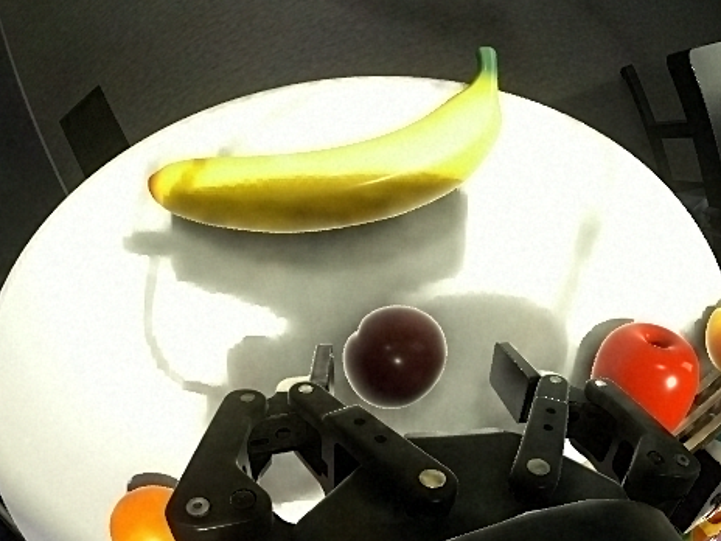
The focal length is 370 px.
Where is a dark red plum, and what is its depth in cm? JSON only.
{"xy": [395, 376], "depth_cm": 15.3}
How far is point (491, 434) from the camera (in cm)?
9.4
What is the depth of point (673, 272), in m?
0.18
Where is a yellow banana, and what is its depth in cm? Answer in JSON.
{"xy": [373, 191], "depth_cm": 14.2}
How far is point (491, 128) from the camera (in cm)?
13.8
